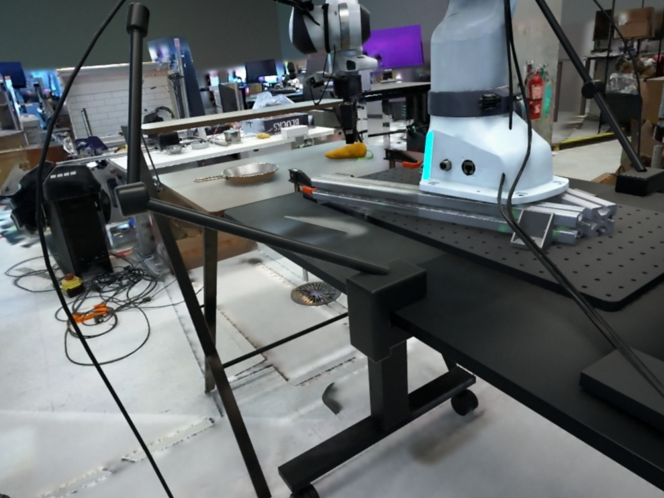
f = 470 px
Q1. Could you work out the distance between the orange plush toy near x=358, y=150 and pixel x=439, y=383? Tell me briefly.
A1. 2.2 feet or so.

Q2. Could you work out the distance between the silver pan near x=233, y=174 and the stop button near x=68, y=289? Tell me briefly.
A2. 4.9 feet or so.

Q3. Could you work out the distance between pixel x=470, y=350 and pixel x=246, y=450? Tell me briefly.
A3. 2.8 feet or so.

Q4. Could you work out the distance between pixel x=614, y=247 and pixel x=82, y=250? Tell me briefly.
A4. 7.8 feet or so.

Q5. Could you work out the distance between pixel x=656, y=472 and pixel x=129, y=301? Tell me briefly.
A5. 7.0 feet or so.

